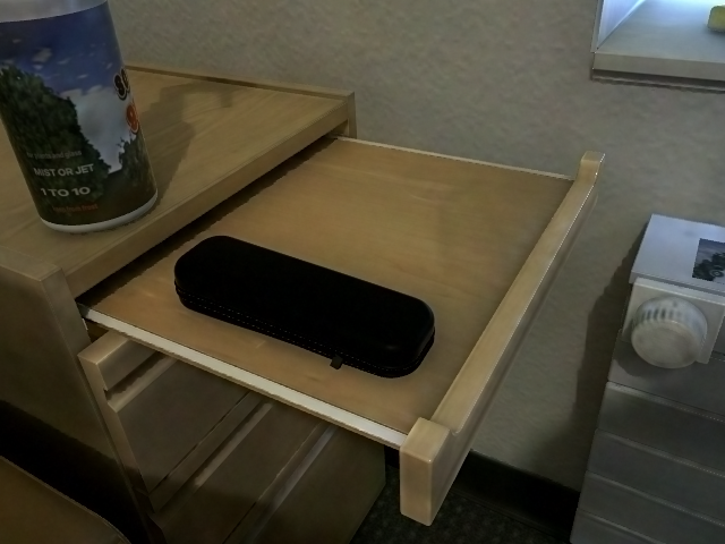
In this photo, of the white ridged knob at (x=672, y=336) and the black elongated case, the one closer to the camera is the black elongated case.
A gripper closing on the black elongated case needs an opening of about fifty-six millimetres.
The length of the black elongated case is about one hundred seventy-six millimetres.
